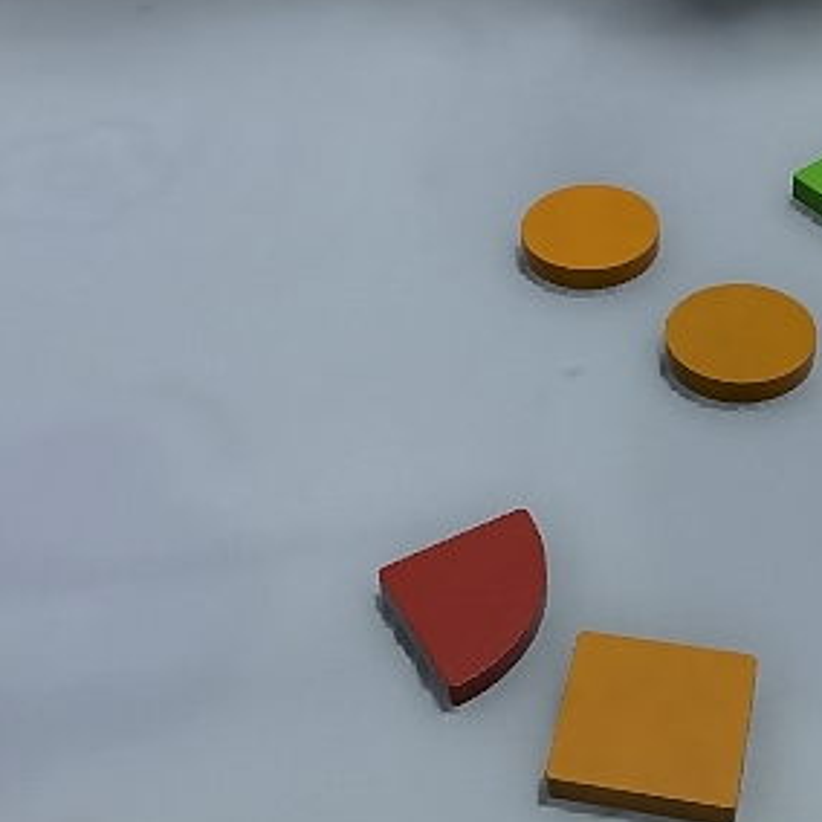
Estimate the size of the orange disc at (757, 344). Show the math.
Physical size: about 2.6 cm
Edges: (662, 344), (816, 344)
Size in pixels = 816 - 662 = 154 px
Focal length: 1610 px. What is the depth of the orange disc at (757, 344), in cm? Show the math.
Depth = focal length * physical size / size in pixels = 1610 * 2.6 / 154 = 27.2 cm
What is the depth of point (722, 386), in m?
0.267
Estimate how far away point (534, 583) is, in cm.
24.0
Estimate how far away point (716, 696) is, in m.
0.223
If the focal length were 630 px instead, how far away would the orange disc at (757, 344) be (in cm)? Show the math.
Depth = focal length * physical size / size in pixels = 630 * 2.6 / 154 = 10.6 cm
